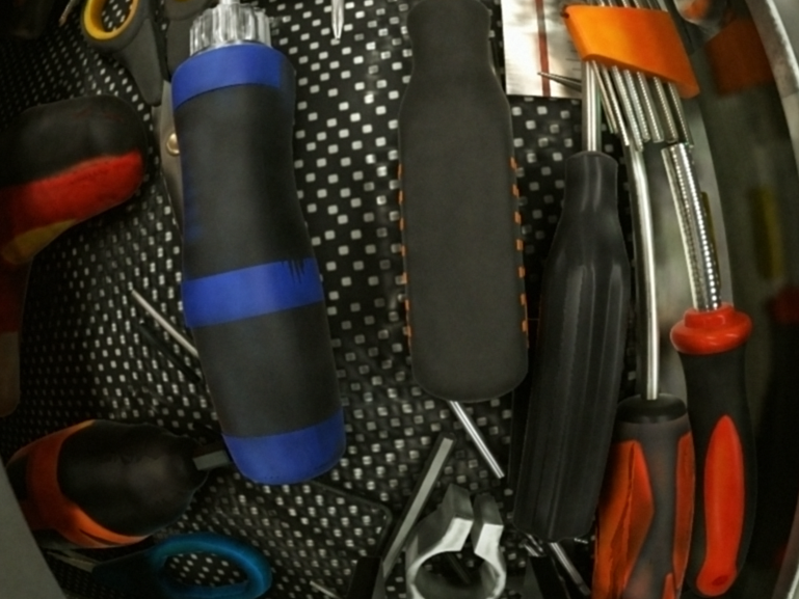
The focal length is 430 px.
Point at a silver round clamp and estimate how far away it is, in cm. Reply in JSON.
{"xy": [478, 590], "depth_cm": 11.3}
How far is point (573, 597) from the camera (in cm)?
12.5
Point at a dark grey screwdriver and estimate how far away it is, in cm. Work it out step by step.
Pixel: (452, 153)
Edge pixels: (398, 142), (513, 135)
Span in the image = sqrt((513 - 398)^2 + (142 - 135)^2) = 115 px
Real span: about 2.6 cm
Depth = focal length * real span / span in the image = 430 * 2.6 / 115 = 9.7 cm
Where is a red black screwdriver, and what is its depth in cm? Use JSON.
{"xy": [728, 454], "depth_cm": 9.9}
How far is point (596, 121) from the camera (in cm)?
10.0
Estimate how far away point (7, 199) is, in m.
0.084
